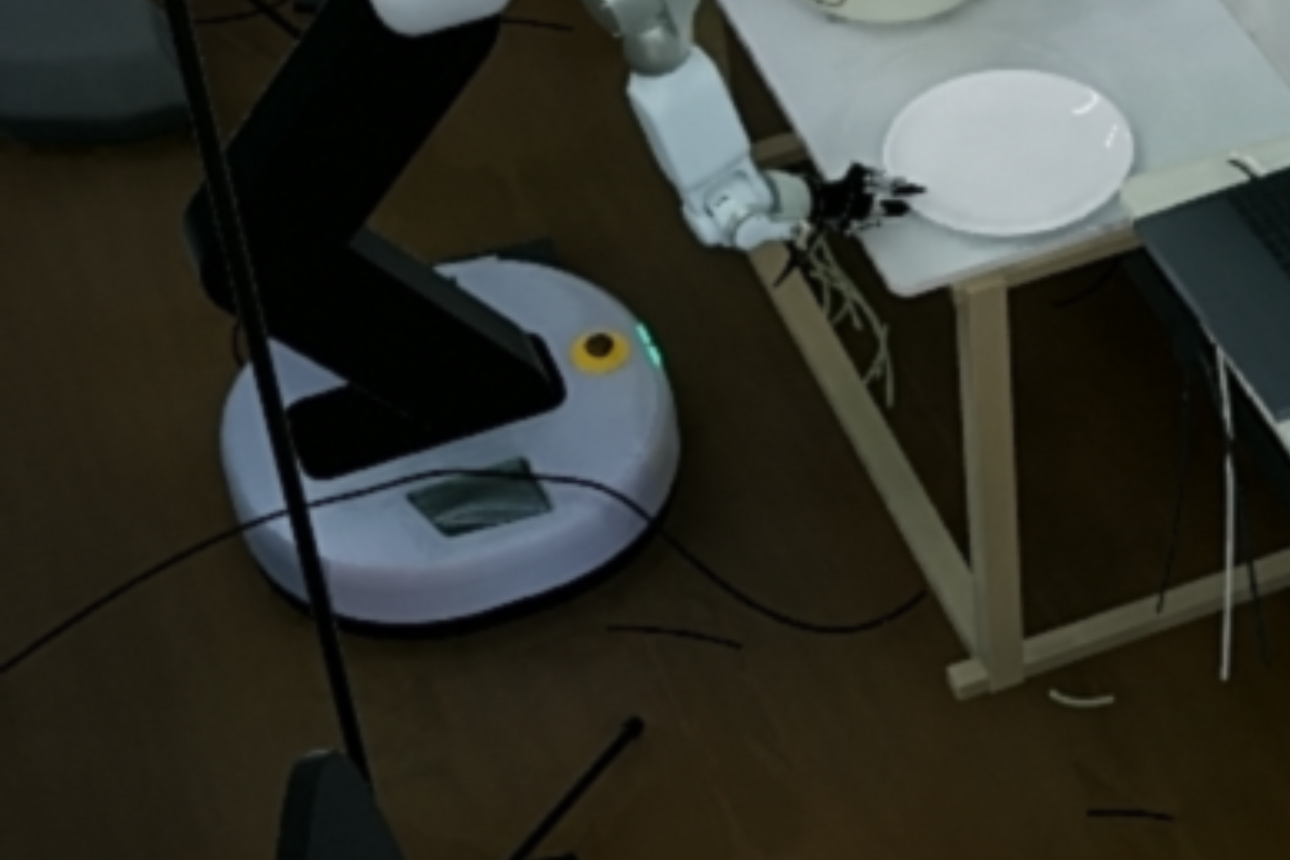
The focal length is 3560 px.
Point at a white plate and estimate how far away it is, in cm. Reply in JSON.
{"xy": [991, 168], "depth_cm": 443.2}
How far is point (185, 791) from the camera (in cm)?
469.9
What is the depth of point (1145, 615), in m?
4.85
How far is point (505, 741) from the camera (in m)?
4.75
